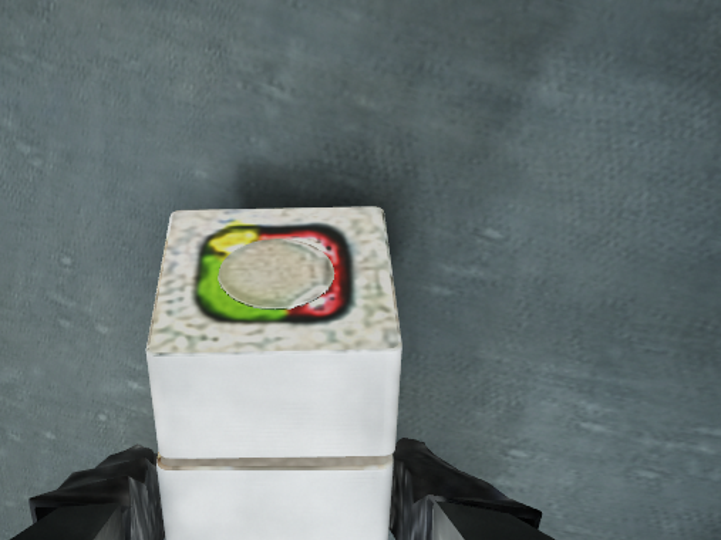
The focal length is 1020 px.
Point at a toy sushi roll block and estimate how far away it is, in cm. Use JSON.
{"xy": [292, 363], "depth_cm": 14.3}
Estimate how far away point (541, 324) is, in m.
0.201
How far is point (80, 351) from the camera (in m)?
0.211
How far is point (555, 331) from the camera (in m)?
0.202
